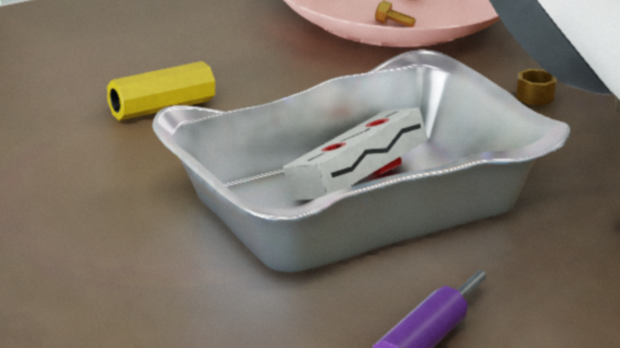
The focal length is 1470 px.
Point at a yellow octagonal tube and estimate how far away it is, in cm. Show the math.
Pixel: (197, 84)
Endpoints: (108, 101), (214, 79)
Size in pixels = sqrt((214 - 108)^2 + (101 - 79)^2) = 108 px
Real size ≈ 7.4 cm
Distance from the camera = focal length * real size / size in pixels = 1470 * 7.4 / 108 = 100.7 cm
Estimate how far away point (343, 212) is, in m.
0.820
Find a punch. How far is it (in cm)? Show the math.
Pixel: (425, 323)
Endpoints: (421, 302), (448, 332)
Size in pixels = sqrt((448 - 421)^2 + (332 - 302)^2) = 40 px
Real size ≈ 2.1 cm
Distance from the camera = focal length * real size / size in pixels = 1470 * 2.1 / 40 = 77.2 cm
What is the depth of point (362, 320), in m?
0.792
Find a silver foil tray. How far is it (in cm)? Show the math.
Pixel: (459, 109)
Endpoints: (199, 196), (547, 117)
Size in pixels = sqrt((547 - 199)^2 + (196 - 117)^2) = 357 px
Real size ≈ 22.0 cm
Distance from the camera = focal length * real size / size in pixels = 1470 * 22.0 / 357 = 90.6 cm
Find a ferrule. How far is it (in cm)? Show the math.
Pixel: (539, 89)
Endpoints: (517, 85), (555, 89)
Size in pixels = sqrt((555 - 517)^2 + (89 - 85)^2) = 38 px
Real size ≈ 2.7 cm
Distance from the camera = focal length * real size / size in pixels = 1470 * 2.7 / 38 = 104.4 cm
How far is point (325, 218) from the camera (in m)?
0.813
